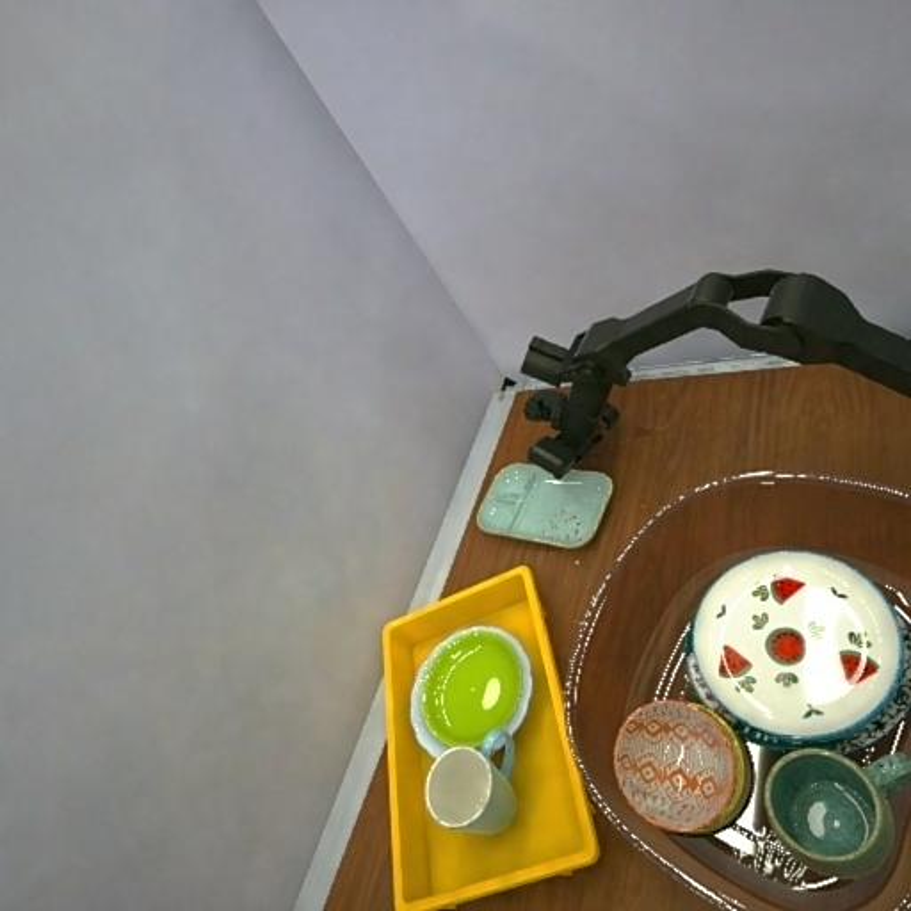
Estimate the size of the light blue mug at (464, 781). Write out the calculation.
Actual span ≈ 10.0 cm
Edge pixels: (427, 781), (510, 781)
Span in the image = 510 - 427 = 83 px
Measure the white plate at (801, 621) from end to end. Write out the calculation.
Actual span ≈ 20.1 cm
Edge pixels: (798, 551), (798, 739)
Span in the image = 739 - 551 = 188 px
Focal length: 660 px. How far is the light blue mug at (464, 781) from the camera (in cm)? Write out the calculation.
Depth = focal length × actual span / span in the image = 660 × 10.0 / 83 = 79.5 cm
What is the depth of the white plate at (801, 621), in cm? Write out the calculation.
Depth = focal length × actual span / span in the image = 660 × 20.1 / 188 = 70.6 cm
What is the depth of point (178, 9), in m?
0.773
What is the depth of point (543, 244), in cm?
103.5
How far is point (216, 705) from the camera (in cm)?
78.5
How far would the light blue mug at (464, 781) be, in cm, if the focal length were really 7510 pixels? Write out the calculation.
Depth = focal length × actual span / span in the image = 7510 × 10.0 / 83 = 904.8 cm
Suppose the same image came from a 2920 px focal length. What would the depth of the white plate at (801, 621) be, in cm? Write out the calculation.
Depth = focal length × actual span / span in the image = 2920 × 20.1 / 188 = 312.2 cm
